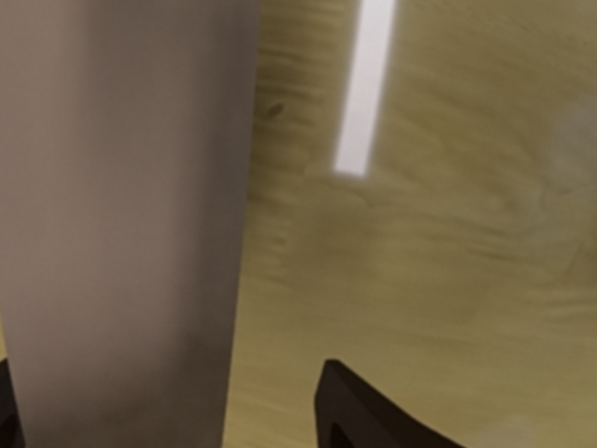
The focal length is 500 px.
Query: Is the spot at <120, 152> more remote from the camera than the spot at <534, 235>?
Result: No.
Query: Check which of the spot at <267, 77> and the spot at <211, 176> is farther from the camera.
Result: The spot at <267, 77>.
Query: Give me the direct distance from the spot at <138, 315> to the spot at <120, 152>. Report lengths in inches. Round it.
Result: 1 in.
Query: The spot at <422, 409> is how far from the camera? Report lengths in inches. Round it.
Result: 10 in.
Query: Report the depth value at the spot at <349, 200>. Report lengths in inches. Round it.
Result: 8 in.
